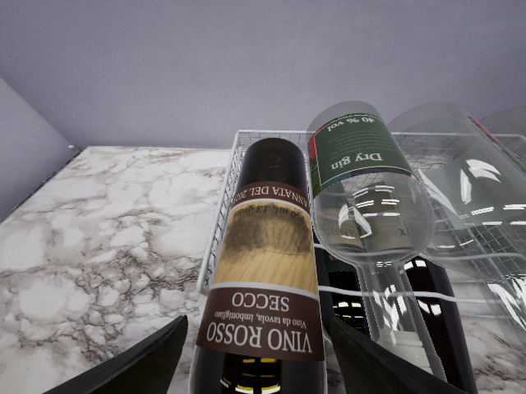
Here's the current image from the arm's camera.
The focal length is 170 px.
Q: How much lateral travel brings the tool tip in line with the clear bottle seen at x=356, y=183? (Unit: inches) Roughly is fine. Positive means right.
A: 3
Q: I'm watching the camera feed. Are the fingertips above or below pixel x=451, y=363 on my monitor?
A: above
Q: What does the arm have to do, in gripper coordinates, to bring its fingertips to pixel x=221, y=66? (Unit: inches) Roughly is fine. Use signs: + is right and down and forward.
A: (-3, -8, 13)
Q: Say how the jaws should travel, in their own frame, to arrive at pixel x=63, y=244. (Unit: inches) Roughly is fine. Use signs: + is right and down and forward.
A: (-14, 4, 7)
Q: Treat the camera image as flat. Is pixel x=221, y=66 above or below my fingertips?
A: above
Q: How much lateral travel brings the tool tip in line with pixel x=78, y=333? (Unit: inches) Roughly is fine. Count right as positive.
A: -10
